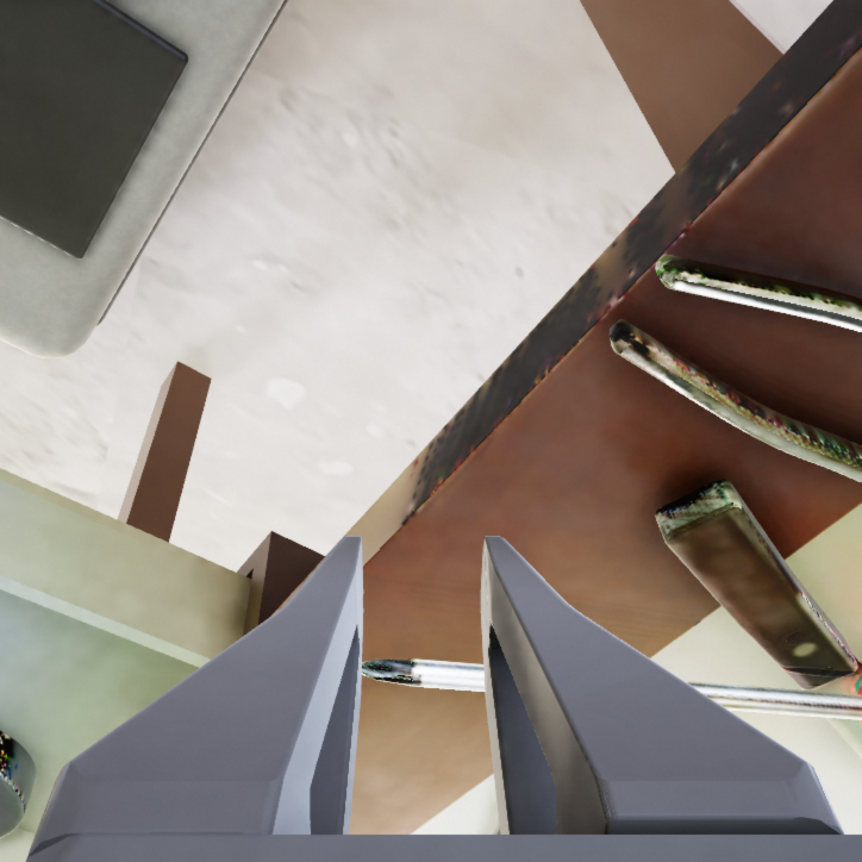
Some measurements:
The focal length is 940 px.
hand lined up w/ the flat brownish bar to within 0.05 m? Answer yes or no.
no

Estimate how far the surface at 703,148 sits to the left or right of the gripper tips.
right by 0.059 m

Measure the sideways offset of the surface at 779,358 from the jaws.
right by 0.080 m

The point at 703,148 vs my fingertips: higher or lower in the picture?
higher

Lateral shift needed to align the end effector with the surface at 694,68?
right by 0.096 m

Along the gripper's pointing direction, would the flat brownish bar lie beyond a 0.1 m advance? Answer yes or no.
no

